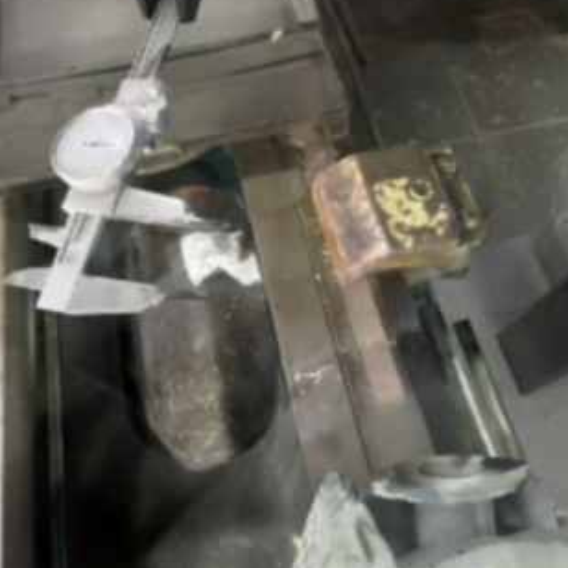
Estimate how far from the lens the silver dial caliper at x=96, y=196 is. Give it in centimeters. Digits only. 22.2
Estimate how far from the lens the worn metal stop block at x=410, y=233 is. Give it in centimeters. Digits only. 33.7
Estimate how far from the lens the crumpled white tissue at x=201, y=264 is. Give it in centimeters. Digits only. 86.0
